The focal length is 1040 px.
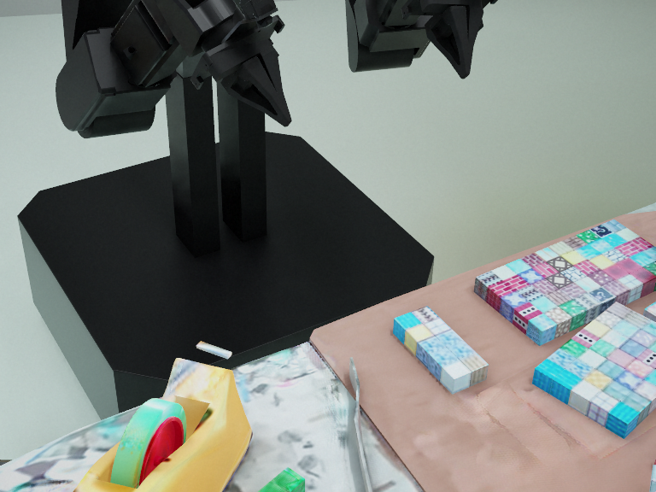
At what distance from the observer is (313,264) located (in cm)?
182.8

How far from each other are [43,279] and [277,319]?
1.559 feet

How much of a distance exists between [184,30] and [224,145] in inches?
28.52

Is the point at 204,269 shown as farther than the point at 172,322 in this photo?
Yes

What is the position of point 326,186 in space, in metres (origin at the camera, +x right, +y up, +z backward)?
(-0.002, 0.116, -2.032)

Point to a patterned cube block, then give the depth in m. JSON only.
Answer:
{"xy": [610, 347], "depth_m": 0.998}

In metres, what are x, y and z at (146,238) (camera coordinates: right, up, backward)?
(-0.328, 0.013, -1.879)

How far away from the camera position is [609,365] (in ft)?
3.206

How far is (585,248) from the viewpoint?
1128 millimetres

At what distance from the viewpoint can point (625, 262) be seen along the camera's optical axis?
1108mm

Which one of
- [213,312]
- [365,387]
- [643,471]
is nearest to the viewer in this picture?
[643,471]

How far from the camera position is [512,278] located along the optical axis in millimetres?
1082

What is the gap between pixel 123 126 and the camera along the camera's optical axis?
1368 mm

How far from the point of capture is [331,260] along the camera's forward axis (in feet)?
6.033

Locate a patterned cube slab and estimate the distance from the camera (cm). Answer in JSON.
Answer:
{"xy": [543, 302], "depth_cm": 105.0}

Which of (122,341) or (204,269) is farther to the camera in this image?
(204,269)

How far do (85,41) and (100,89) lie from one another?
0.062 metres

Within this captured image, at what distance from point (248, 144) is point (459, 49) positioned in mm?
634

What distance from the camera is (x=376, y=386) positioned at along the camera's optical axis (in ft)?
3.203
